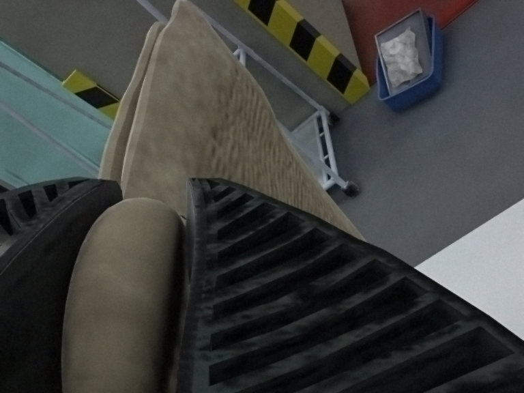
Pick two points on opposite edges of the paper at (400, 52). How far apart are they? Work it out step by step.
Actual size ≈ 14.9 cm
Edges: (396, 37), (409, 80)
Size in the image = sqrt((409 - 396)^2 + (80 - 37)^2) = 45 px
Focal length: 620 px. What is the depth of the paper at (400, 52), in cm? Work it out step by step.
Depth = focal length * actual size / size in the image = 620 * 14.9 / 45 = 205.3 cm
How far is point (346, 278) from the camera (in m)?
0.052
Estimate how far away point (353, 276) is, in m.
0.053
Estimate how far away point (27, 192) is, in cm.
6.7
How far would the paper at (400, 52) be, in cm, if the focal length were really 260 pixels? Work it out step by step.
Depth = focal length * actual size / size in the image = 260 * 14.9 / 45 = 86.1 cm
